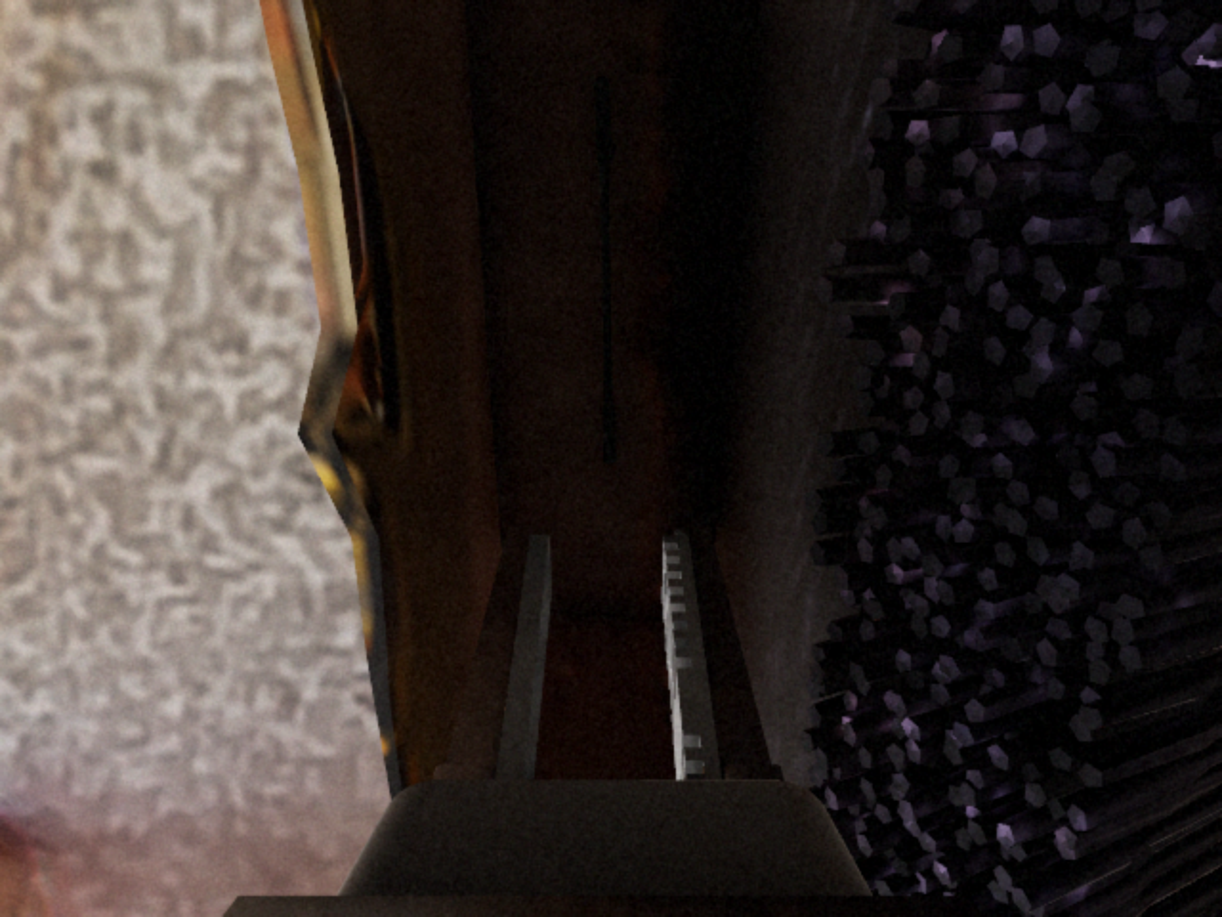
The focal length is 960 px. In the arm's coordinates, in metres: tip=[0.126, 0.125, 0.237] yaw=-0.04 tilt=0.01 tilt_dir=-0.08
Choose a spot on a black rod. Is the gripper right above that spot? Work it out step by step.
Black rod: at (602, 149)
Spot straight below the gripper: (604, 290)
Gap right in the picture ~ -0.001 m
Gap up in the picture ~ 0.040 m
Picture right, in the arm's axes = (cos(yaw), sin(yaw)) = (cos(-0.04), sin(-0.04)) = (0.999, -0.040)
Picture up, in the arm's axes = (-sin(yaw), cos(yaw)) = (0.040, 0.999)
Move = gap right * picture right + gap up * picture up = -0.001 * (0.999, -0.040) + 0.040 * (0.040, 0.999) = (0.001, 0.040) m
New position = tip + move = (0.126, 0.125) + (0.001, 0.040) = (0.127, 0.165) m
Length of the move = sqrt(0.001**2 + 0.040**2) = 0.040 m
Lined up (within 0.02 m)? 0.040 >= 0.02, so no
